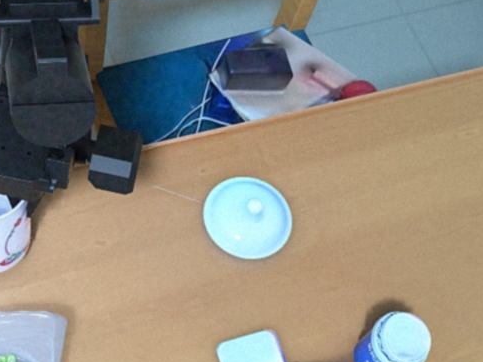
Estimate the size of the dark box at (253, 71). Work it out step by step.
Physical size ≈ 11.8 cm
Edge pixels: (219, 72), (291, 70)
Size in the image = √((291 − 219)² + (72 − 70)²) = 72 px
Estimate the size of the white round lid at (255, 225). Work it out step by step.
Physical size ≈ 10.0 cm
Edge pixels: (216, 186), (278, 249)
Size in the image = √((278 − 216)² + (249 − 186)²) = 88 px
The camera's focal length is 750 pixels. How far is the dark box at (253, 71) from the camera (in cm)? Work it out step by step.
Distance = focal length × physical size ÷ size in the image = 750 × 11.8 ÷ 72 = 122.9 cm
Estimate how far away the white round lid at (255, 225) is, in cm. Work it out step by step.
Distance = focal length × physical size ÷ size in the image = 750 × 10.0 ÷ 88 = 85.2 cm
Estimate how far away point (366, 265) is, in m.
0.849
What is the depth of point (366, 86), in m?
1.257
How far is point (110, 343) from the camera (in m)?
0.775
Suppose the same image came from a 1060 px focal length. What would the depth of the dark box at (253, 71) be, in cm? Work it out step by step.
Distance = focal length × physical size ÷ size in the image = 1060 × 11.8 ÷ 72 = 173.7 cm
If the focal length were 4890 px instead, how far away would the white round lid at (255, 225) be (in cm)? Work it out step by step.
Distance = focal length × physical size ÷ size in the image = 4890 × 10.0 ÷ 88 = 555.7 cm
